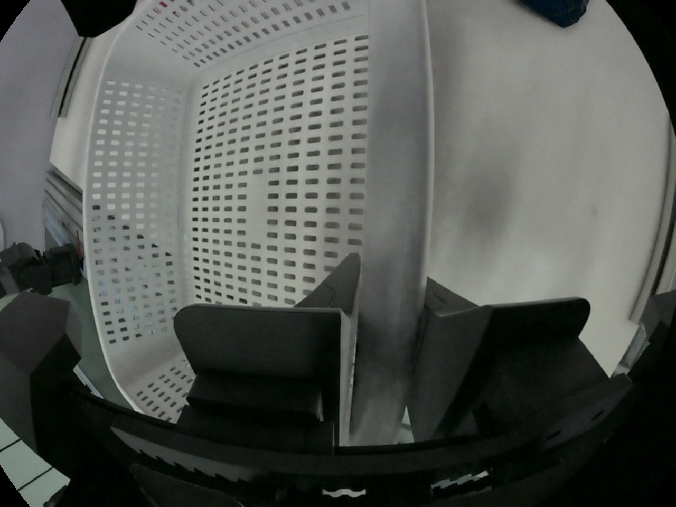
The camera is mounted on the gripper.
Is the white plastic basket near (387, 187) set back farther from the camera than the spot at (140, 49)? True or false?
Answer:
false
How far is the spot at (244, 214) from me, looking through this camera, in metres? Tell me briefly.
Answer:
The spot at (244, 214) has a depth from the camera of 0.204 metres.
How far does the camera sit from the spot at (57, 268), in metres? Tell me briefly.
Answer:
Looking through the camera, the spot at (57, 268) is about 0.305 metres away.
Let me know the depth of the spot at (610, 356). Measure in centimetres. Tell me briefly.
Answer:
The range from the camera to the spot at (610, 356) is 16.9 centimetres.
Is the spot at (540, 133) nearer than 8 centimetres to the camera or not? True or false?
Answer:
false
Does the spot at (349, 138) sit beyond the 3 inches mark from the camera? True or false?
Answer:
true
